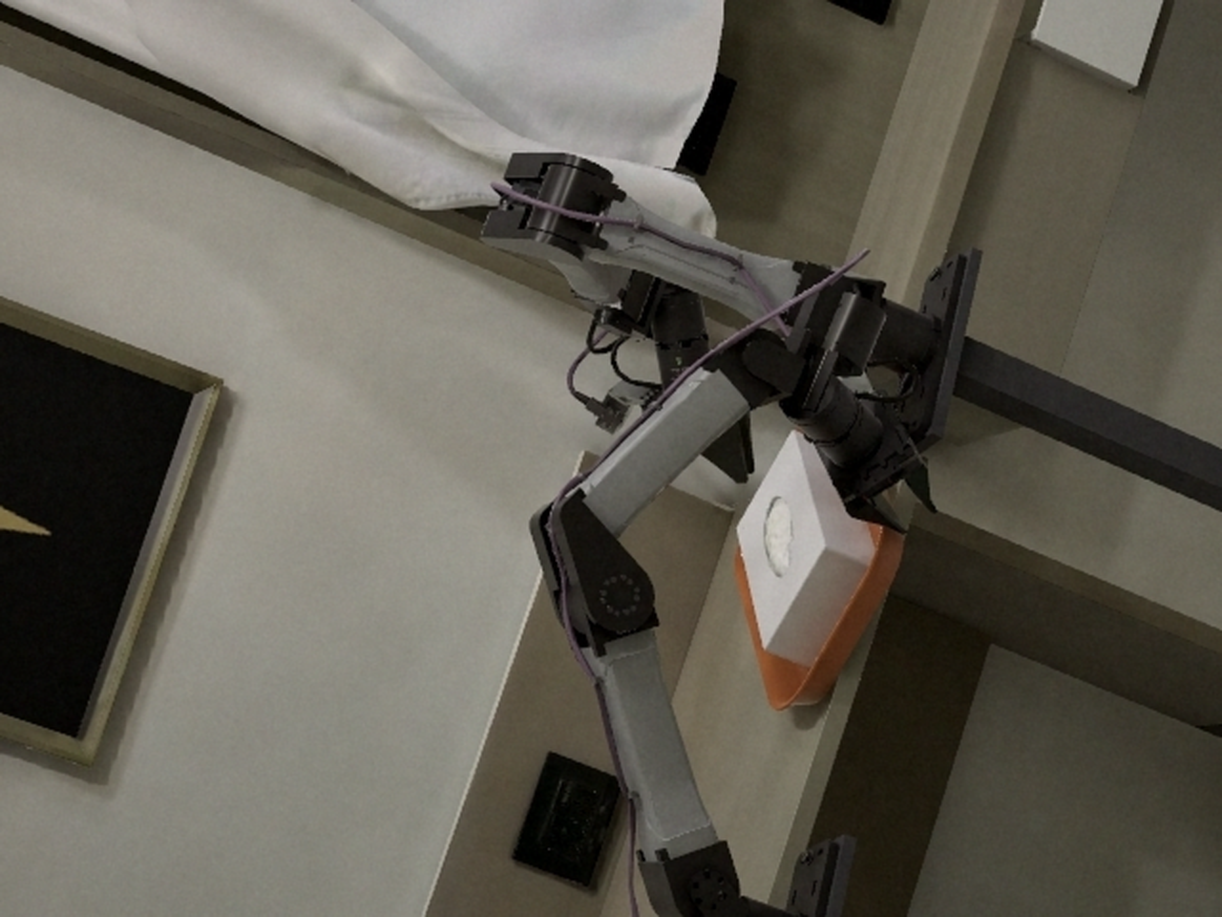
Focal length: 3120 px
Looking at the picture, what's the actual width of the black wall socket near (594,831)?
Answer:
0.09 meters.
